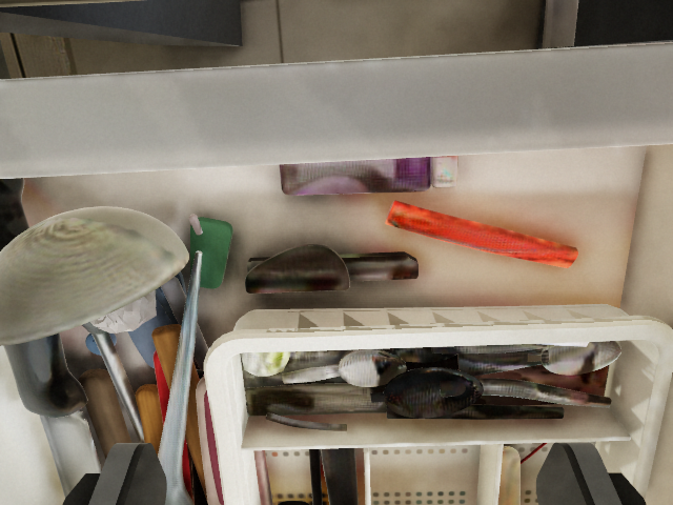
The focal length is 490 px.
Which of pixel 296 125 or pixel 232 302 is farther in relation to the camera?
pixel 232 302

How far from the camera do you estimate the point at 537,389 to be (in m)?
0.23

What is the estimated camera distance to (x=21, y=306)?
16.5 centimetres

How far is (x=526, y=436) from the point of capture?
0.23 metres

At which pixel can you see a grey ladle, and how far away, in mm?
[119,254], 177 mm

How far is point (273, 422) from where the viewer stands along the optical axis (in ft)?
0.81

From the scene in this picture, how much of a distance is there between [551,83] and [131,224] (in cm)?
15.5

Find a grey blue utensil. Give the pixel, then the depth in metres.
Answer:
(172, 475), 0.261 metres

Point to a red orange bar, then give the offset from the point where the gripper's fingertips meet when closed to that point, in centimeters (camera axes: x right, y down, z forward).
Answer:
[449,226], offset (4.8, -5.5, 11.1)

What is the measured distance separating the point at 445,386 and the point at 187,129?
0.589 ft

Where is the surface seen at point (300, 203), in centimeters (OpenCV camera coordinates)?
(-1.7, -2.3, 23.2)

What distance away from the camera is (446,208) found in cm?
23.1

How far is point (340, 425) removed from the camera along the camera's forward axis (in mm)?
240

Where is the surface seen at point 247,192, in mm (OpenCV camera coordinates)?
(-42, -28, 231)

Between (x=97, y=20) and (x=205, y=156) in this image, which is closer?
(x=205, y=156)

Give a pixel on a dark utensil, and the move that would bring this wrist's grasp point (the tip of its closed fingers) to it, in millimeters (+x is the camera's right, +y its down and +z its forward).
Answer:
(312, 275), offset (-14, -32, 112)

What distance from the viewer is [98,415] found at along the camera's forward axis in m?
0.27

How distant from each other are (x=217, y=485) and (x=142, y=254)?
147 millimetres

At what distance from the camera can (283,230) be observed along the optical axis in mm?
238

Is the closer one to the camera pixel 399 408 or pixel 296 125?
pixel 296 125

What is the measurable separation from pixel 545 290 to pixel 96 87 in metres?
0.22
